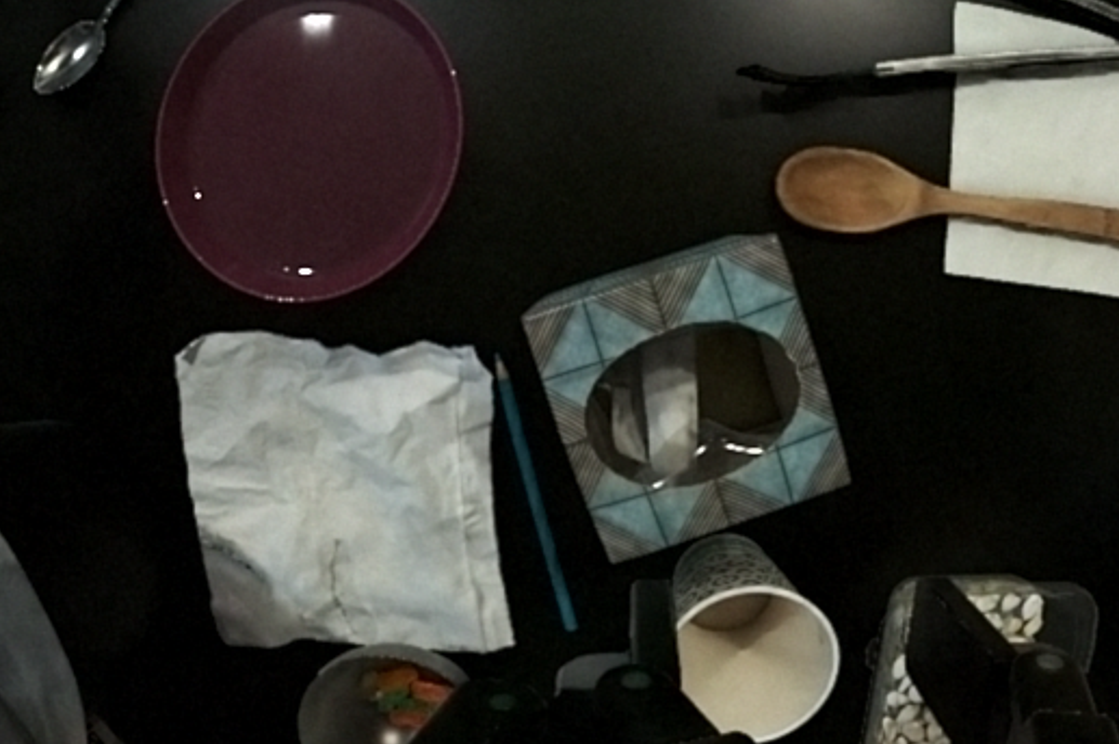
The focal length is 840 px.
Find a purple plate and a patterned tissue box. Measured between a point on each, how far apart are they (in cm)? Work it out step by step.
Purple plate: at (327, 161), depth ≈ 44.3 cm
Patterned tissue box: at (749, 373), depth ≈ 47.3 cm
Offset across the image ≈ 26.9 cm
Depth offset = 47.3 - 44.3 = 3.0 cm
Distance = √(offset across the image² + depth offset²) = √(26.9² + 3.0²) = 27.1 cm
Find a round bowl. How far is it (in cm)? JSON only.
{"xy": [343, 723], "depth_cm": 49.6}
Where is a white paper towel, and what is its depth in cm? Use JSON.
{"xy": [1035, 143], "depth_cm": 44.5}
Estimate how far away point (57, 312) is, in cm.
46.4
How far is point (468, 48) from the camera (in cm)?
43.7
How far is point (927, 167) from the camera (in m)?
0.451
